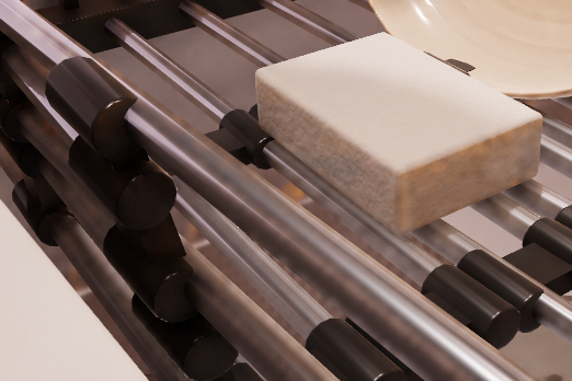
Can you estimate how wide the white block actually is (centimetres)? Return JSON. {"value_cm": 7.3}
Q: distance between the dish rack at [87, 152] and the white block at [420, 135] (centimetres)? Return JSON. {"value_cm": 9.2}
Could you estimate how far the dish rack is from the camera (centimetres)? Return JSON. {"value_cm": 16.3}
